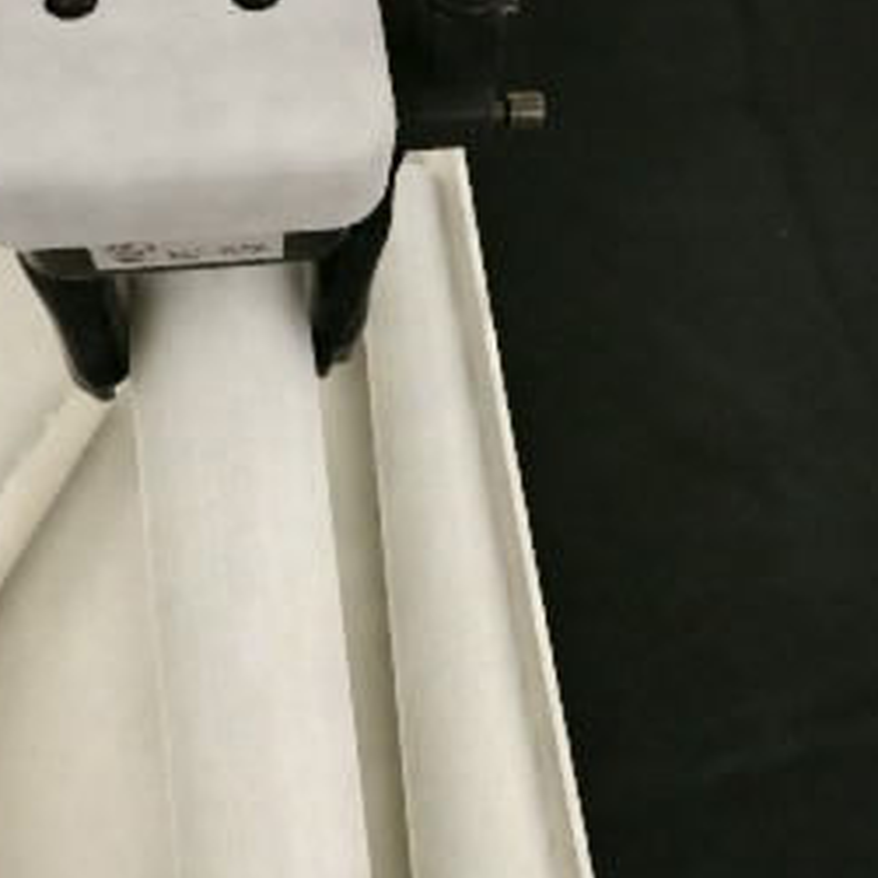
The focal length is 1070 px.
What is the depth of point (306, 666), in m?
0.197
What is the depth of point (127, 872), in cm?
25.0
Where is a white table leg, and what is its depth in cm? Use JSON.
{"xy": [302, 778], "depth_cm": 18.9}
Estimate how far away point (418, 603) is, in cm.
26.0
